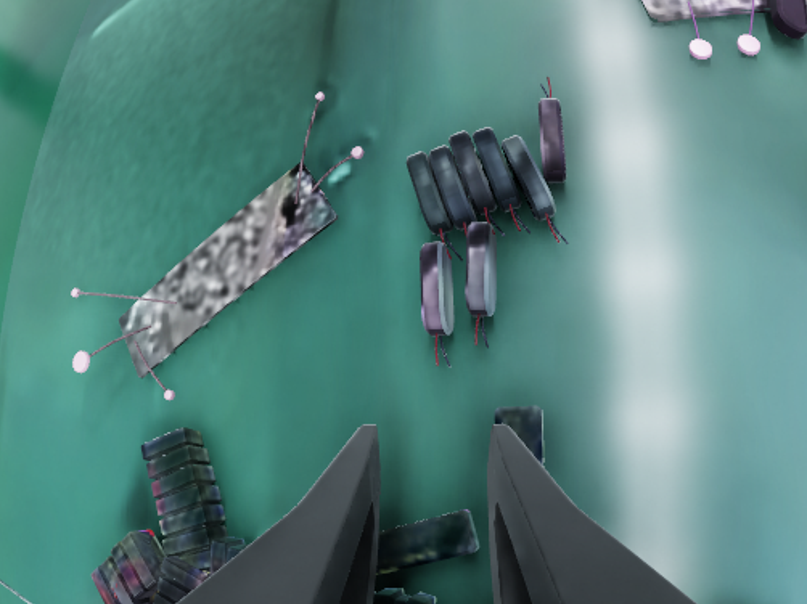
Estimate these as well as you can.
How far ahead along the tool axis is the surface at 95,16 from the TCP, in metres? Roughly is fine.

0.18 m

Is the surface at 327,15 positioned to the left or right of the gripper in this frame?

left

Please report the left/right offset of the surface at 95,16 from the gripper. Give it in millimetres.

left 158 mm

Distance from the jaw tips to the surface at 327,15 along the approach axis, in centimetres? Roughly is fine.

12 cm

